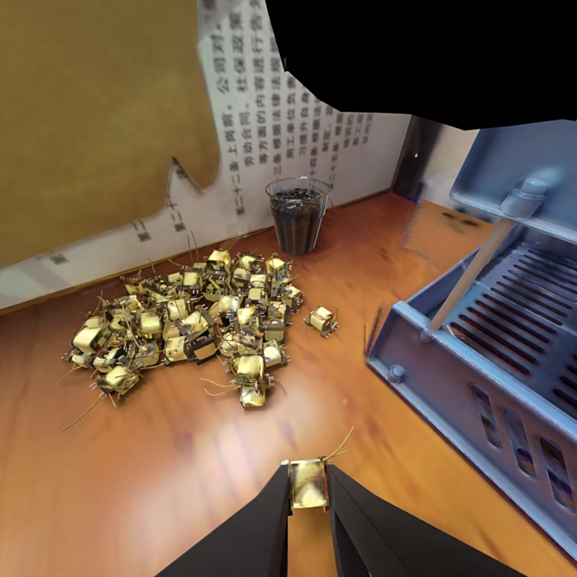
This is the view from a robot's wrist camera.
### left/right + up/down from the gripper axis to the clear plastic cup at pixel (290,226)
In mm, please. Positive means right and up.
(-5, 145)

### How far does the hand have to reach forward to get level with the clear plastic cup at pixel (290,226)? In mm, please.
120

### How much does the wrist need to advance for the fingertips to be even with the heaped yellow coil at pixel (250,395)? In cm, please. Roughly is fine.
4

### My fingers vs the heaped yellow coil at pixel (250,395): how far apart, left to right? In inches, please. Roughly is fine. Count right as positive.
-1

